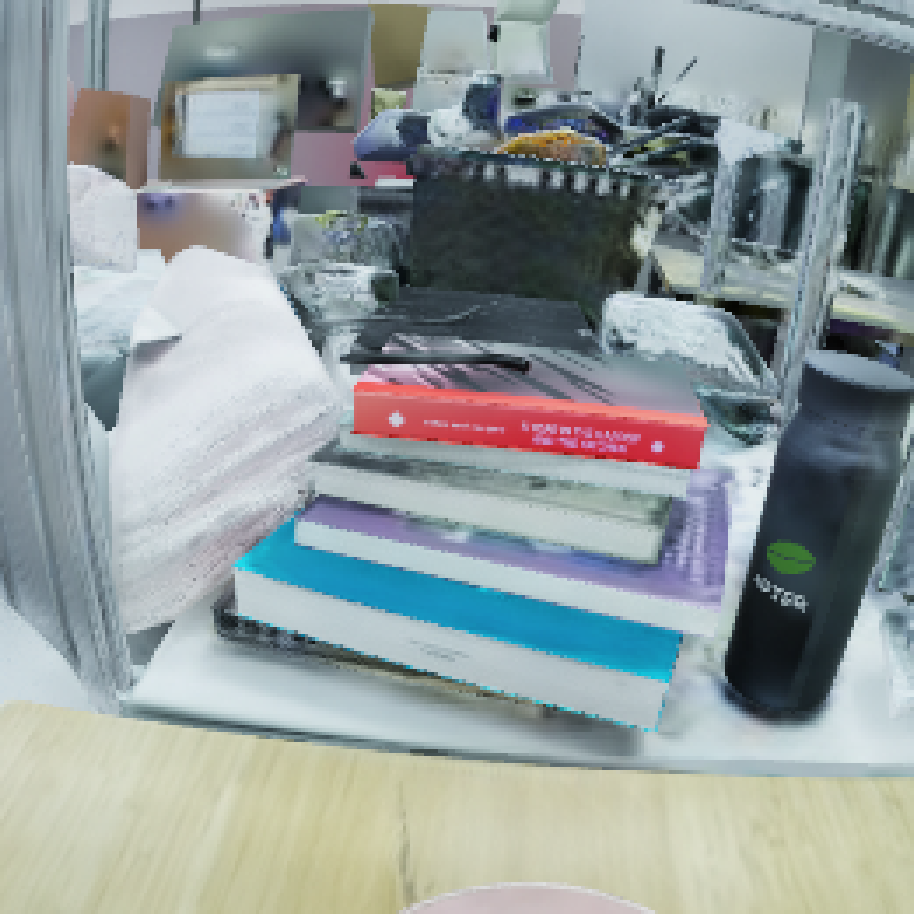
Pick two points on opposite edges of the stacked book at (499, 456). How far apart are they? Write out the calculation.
True size ≈ 23.4 cm
Endpoints: (340, 427), (685, 490)
Apparent size = sqrt((685 - 340)^2 + (490 - 427)^2) = 351 px
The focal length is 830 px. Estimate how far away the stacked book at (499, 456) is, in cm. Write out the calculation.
Depth = focal length * true size / apparent size = 830 * 23.4 / 351 = 55.3 cm
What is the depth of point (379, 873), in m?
0.33
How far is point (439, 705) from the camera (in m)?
0.51
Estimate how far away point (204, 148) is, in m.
1.38
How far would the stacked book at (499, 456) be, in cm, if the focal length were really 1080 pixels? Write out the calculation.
Depth = focal length * true size / apparent size = 1080 * 23.4 / 351 = 72.0 cm
